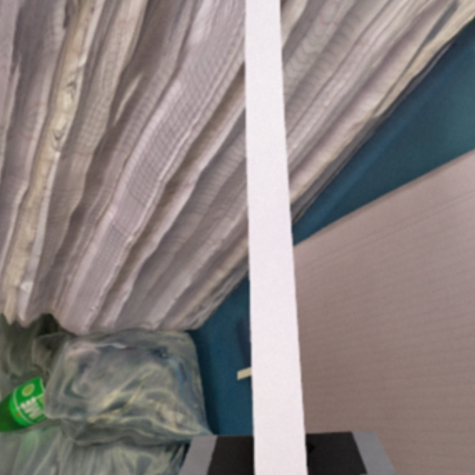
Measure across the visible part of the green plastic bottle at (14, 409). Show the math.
True size ≈ 6.9 cm
Edges: (6, 395), (25, 427)
Size in the image = √((25 - 6)² + (427 - 395)²) = 37 px
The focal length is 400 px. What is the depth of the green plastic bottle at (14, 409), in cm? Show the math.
Depth = focal length × true size / size in the image = 400 × 6.9 / 37 = 74.6 cm
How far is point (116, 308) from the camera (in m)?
0.560
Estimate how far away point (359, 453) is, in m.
0.074
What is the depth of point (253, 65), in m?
0.091
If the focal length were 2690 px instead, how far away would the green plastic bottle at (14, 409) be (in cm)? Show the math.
Depth = focal length × true size / size in the image = 2690 × 6.9 / 37 = 501.6 cm
